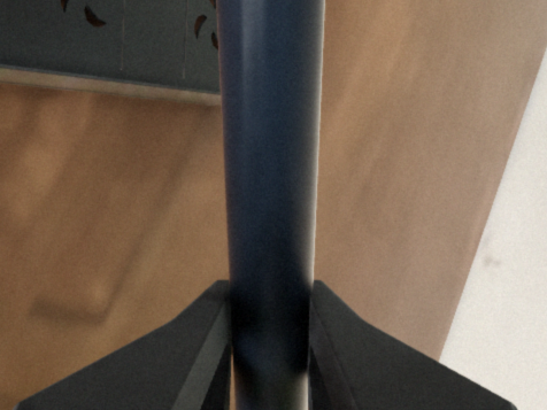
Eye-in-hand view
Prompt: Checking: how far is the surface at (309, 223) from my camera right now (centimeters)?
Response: About 14 centimeters

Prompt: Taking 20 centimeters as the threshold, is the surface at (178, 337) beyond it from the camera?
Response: No

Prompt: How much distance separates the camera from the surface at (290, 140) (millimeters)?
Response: About 128 millimeters

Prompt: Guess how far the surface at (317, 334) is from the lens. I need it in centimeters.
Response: About 14 centimeters

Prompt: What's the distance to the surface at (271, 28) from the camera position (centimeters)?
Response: About 12 centimeters

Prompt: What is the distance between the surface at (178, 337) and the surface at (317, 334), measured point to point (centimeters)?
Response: About 3 centimeters

